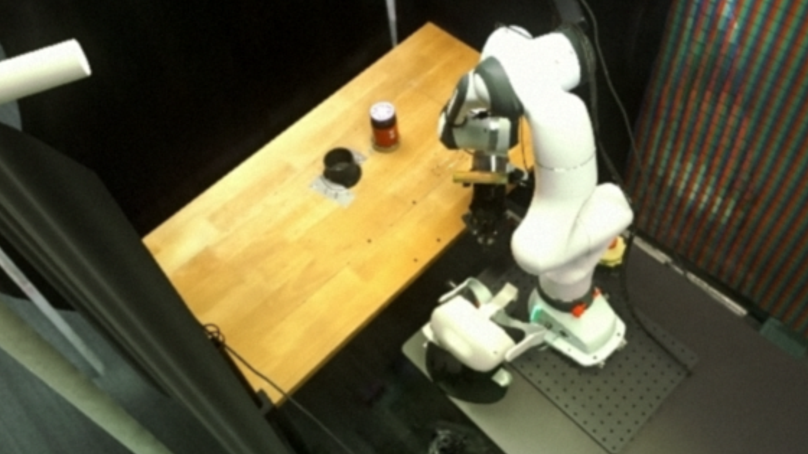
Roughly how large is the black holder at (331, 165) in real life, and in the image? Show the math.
Real size ~ 11.2 cm
Edge pixels: (323, 157), (360, 176)
Size in pixels = sqrt((360 - 323)**2 + (176 - 157)**2) = 42 px
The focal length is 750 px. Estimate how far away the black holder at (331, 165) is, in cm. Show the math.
Depth = focal length * real size / size in pixels = 750 * 11.2 / 42 = 200.0 cm
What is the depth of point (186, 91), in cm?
206.9
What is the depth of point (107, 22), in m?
1.77
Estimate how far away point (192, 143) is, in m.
2.23
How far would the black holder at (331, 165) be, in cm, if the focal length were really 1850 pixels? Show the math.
Depth = focal length * real size / size in pixels = 1850 * 11.2 / 42 = 493.3 cm
